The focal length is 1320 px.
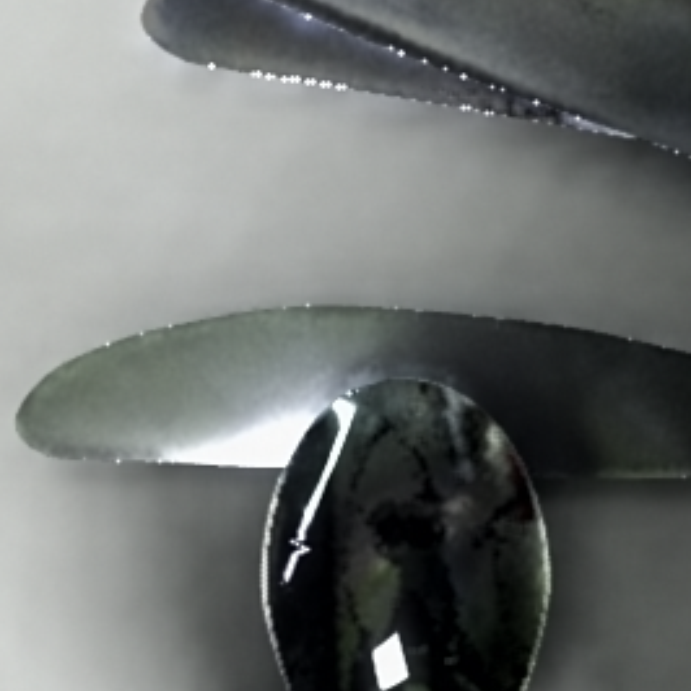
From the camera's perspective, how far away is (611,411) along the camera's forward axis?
14.6 cm

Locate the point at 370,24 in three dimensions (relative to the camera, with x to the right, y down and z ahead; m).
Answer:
(0.003, -0.034, 0.143)

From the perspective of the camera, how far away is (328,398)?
0.490 ft

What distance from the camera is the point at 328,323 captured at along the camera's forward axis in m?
0.149

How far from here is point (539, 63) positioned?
0.466 feet

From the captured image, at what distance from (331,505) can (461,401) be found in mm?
18

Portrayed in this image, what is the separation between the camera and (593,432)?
0.482 feet

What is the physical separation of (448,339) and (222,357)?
25mm

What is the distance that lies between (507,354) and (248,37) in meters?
0.045

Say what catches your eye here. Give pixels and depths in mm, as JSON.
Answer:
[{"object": "silver spoon", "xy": [364, 596], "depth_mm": 141}, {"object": "silver knife", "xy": [596, 401], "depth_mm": 146}]

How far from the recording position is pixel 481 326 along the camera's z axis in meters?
0.147

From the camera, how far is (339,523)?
0.468 feet

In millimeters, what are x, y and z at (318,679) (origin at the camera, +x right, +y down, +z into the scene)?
(-3, 36, 143)

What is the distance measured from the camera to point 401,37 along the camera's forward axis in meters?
0.143
